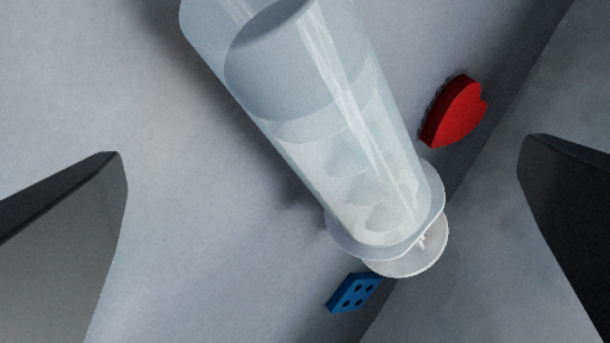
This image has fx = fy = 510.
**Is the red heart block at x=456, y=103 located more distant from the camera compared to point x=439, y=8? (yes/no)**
Yes

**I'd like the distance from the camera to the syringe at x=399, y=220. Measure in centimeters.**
About 31.0 centimeters

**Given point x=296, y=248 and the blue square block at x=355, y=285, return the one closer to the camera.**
Point x=296, y=248

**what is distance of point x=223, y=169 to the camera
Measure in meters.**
About 0.304 meters

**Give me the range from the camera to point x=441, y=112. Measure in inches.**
About 15.0 inches

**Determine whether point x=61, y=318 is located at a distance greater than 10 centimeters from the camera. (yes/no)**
No

